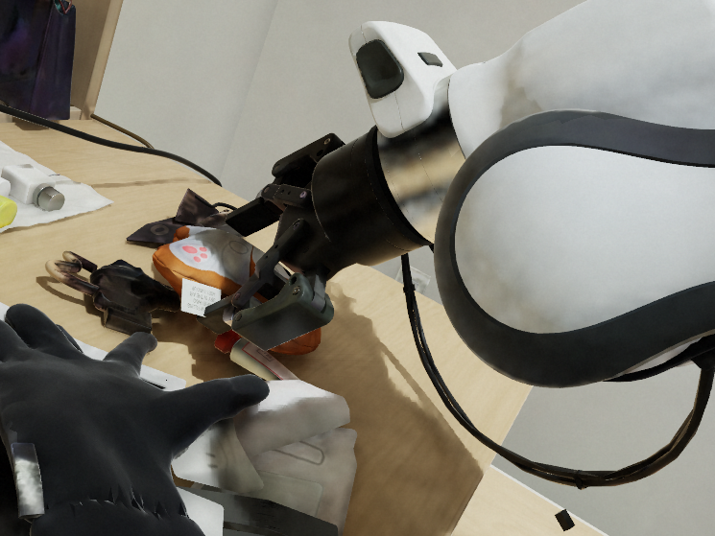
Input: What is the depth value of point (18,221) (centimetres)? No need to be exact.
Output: 57 cm
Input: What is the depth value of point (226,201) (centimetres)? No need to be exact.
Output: 78 cm
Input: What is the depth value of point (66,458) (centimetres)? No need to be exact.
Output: 29 cm
